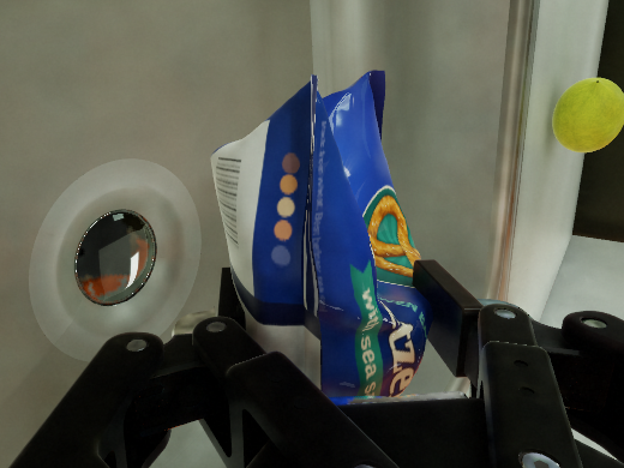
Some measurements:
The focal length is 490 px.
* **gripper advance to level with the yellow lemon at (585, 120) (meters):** 0.21
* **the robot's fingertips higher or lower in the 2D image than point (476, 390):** higher
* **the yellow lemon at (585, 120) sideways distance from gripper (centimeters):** 24 right
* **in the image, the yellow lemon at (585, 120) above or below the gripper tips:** above
